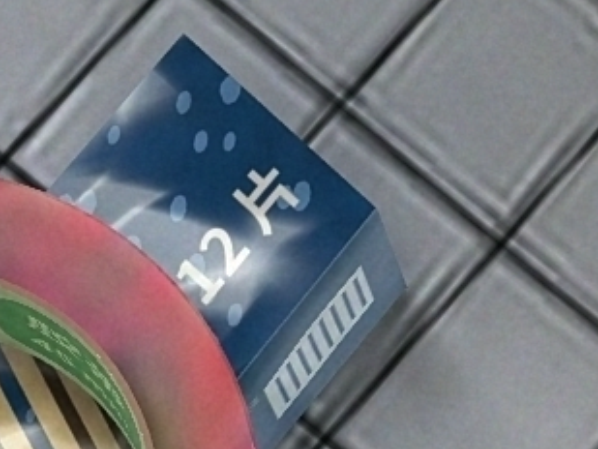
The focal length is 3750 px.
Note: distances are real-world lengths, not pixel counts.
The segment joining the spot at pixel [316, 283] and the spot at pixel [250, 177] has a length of 0.021 metres.
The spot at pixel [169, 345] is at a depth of 0.577 metres.
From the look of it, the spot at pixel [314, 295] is 0.628 metres from the camera.
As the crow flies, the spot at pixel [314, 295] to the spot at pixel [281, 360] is 0.014 metres.
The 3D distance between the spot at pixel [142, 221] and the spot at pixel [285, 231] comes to 0.024 metres.
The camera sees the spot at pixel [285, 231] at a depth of 0.627 metres.
